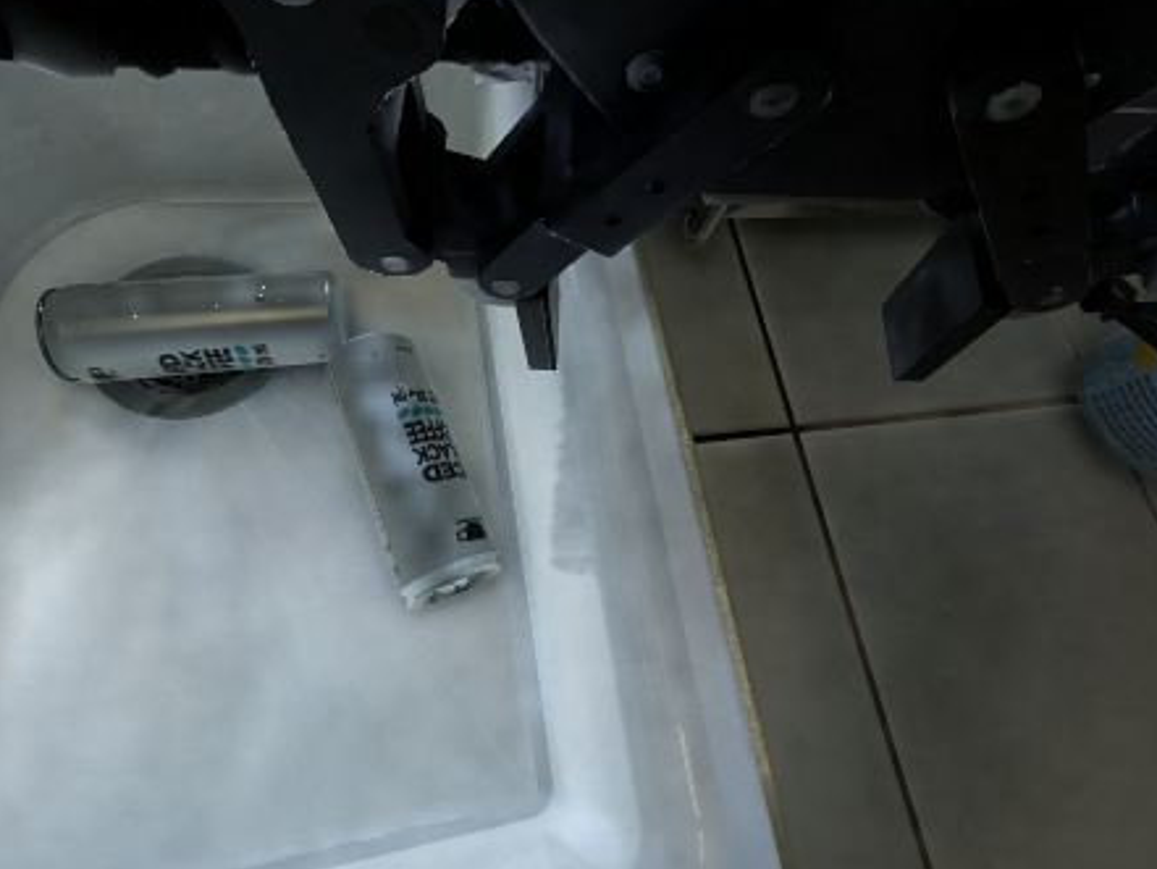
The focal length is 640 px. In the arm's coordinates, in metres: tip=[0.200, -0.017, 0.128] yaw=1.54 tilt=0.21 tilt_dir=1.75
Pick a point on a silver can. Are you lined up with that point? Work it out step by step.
Silver can: at (434, 563)
Going straight down, the gripper lands at: (634, 440)
Gap right in the image: about -0.069 m
Gap up in the image: about -0.026 m
Image right, in the arm's axes = (cos(yaw), sin(yaw)) = (cos(1.54), sin(1.54)) = (0.031, 1.000)
Image up, in the arm's axes = (-sin(yaw), cos(yaw)) = (-1.000, 0.031)
Move = gap right * image right + gap up * image up = -0.069 * (0.031, 1.000) + (-0.026) * (-1.000, 0.031) = (0.024, -0.070) m
New position = tip + move = (0.200, -0.017) + (0.024, -0.070) = (0.224, -0.087) m
Length of the move = sqrt(0.024^2 + (-0.070)^2) = 0.074 m
Lined up (within 0.02 m)? 0.074 >= 0.02, so no
